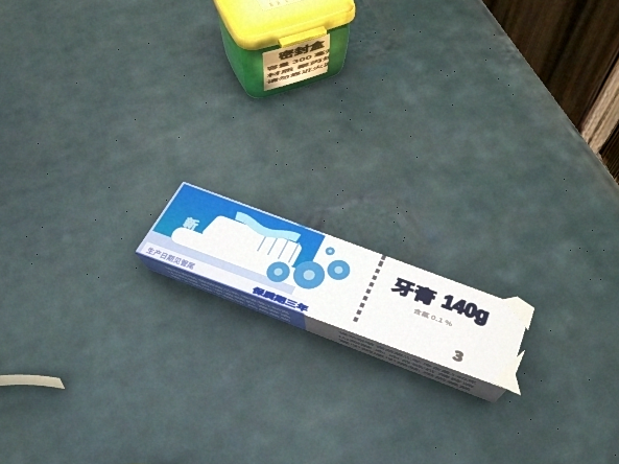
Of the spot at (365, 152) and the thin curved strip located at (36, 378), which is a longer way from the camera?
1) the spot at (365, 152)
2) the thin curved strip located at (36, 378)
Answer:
1
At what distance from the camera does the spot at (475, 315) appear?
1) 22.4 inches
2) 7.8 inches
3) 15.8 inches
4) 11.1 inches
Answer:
3
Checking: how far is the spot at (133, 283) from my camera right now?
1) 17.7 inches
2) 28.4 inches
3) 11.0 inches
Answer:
1
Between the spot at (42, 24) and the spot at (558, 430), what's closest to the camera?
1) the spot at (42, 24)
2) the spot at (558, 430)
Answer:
2
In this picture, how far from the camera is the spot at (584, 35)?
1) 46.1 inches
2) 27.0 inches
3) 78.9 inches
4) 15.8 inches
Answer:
1
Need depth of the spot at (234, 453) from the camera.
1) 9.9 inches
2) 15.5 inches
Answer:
2
